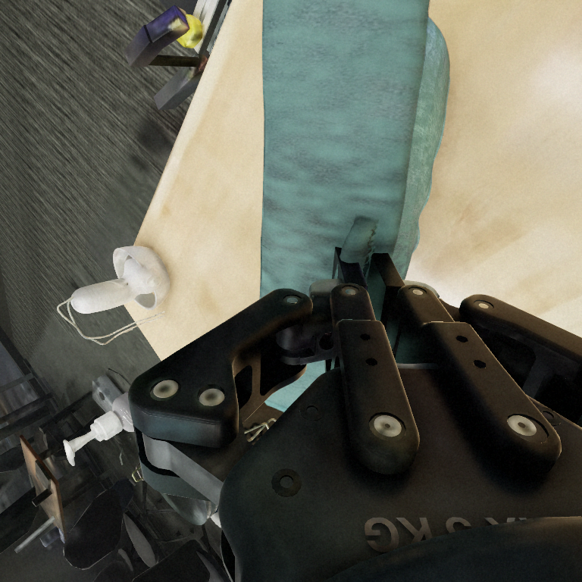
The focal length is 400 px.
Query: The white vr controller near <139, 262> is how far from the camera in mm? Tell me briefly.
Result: Looking through the camera, the white vr controller near <139, 262> is about 551 mm away.
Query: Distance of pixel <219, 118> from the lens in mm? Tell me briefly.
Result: From the viewpoint of this photo, pixel <219, 118> is 412 mm away.
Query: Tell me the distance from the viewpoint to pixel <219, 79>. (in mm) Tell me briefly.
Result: In this image, the depth of pixel <219, 79> is roughly 394 mm.
